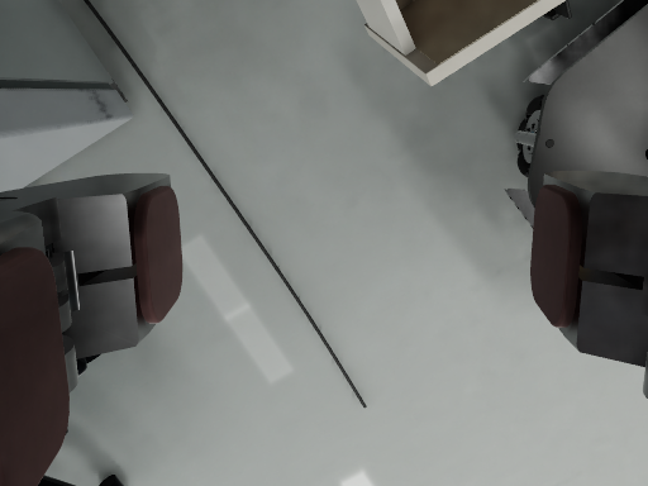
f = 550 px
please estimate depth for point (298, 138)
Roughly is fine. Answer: Approx. 106 centimeters.
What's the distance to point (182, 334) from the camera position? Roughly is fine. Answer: Approx. 116 centimeters.
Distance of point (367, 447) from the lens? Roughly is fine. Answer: Approx. 124 centimeters.
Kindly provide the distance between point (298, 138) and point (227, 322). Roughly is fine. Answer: Approx. 41 centimeters.
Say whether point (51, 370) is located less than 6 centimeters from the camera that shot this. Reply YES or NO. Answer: NO.
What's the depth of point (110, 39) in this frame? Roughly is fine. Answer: Approx. 100 centimeters.
